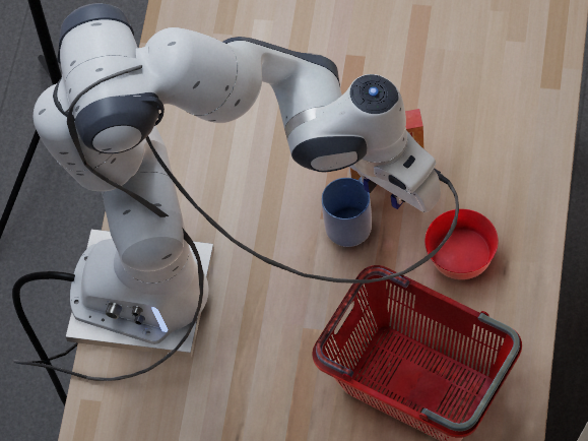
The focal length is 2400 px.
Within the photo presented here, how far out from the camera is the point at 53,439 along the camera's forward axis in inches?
183.75

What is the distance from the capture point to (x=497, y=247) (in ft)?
12.695

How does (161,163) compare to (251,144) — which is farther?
(251,144)

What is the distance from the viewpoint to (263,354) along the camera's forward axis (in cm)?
385.8

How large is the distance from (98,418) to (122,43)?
770mm

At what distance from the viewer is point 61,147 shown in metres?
3.370

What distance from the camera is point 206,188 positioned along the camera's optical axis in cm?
401.3

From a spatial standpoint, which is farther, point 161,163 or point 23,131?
point 23,131

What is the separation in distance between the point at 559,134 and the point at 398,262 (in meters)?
0.358

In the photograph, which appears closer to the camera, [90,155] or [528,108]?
[90,155]

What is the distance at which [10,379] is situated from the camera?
4736 mm

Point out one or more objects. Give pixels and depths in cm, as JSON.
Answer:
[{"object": "blue cup", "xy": [346, 229], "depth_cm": 387.9}, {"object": "red basket", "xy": [419, 377], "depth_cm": 381.5}]

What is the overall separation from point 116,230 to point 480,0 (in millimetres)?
933

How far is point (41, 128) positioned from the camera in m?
3.360

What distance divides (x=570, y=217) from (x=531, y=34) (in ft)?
2.587

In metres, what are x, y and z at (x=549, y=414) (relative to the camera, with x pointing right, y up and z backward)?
(0.492, -0.372, -4.622)

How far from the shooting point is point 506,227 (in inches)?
155.10

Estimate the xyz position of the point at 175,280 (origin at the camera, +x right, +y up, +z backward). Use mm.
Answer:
(-186, -95, -3768)
